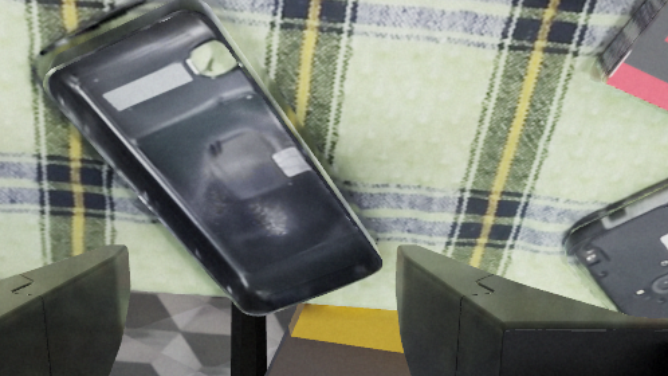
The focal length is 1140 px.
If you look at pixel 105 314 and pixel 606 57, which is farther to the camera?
pixel 606 57

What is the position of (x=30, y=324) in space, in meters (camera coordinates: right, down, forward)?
(-0.044, 0.020, 0.163)

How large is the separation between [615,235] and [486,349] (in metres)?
0.243

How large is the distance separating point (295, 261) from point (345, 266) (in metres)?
0.017

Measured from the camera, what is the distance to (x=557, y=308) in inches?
6.31

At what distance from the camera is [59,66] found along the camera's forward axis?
0.319 meters

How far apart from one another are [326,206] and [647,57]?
111mm

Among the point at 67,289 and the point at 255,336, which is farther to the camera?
the point at 255,336

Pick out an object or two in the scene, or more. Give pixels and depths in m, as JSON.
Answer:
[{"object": "black phone back cover", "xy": [183, 116], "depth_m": 0.347}]

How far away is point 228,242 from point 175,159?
41 millimetres

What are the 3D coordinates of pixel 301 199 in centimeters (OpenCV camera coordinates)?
(-1.1, 0.4, 37.4)

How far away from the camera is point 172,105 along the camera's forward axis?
343 mm

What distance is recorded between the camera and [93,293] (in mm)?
192

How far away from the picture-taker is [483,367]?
160 millimetres

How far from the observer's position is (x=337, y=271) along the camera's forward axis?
0.395 meters

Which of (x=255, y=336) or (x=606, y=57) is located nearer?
(x=606, y=57)

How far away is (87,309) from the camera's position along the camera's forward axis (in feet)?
0.623

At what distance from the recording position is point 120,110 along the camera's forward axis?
34.4cm
